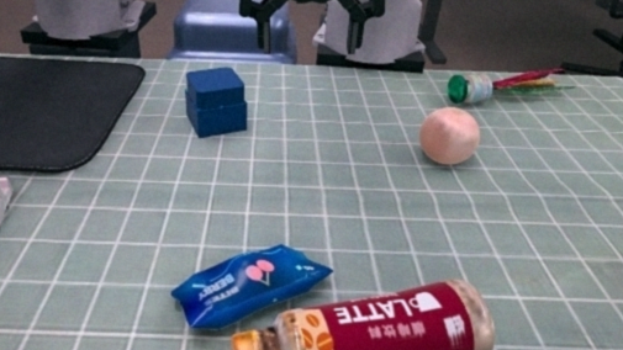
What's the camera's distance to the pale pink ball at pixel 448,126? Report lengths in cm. 54.6cm.
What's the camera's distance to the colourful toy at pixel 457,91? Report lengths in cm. 70.1cm.
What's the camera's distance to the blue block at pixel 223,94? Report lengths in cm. 56.8cm.
